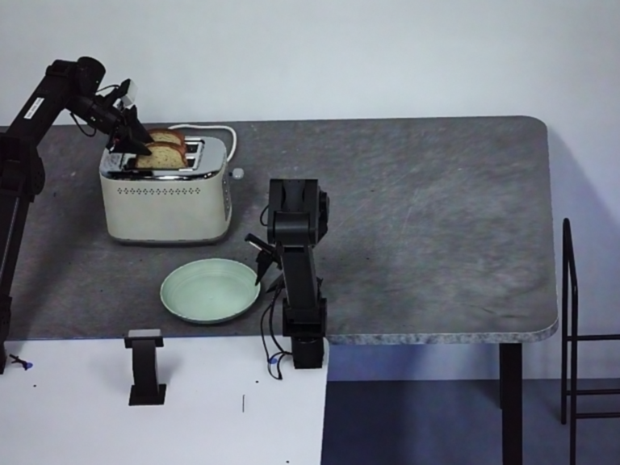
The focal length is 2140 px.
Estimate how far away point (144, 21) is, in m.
4.62
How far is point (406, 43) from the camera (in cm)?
461.4
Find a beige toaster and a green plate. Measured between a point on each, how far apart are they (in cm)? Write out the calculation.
Beige toaster: at (157, 211), depth ≈ 430.9 cm
Green plate: at (222, 293), depth ≈ 422.5 cm
Offset across the image ≈ 21.2 cm
Depth offset = 430.9 − 422.5 = 8.4 cm
Distance = √(offset across the image² + depth offset²) = √(21.2² + 8.4²) = 22.8 cm
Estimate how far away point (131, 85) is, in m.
4.24
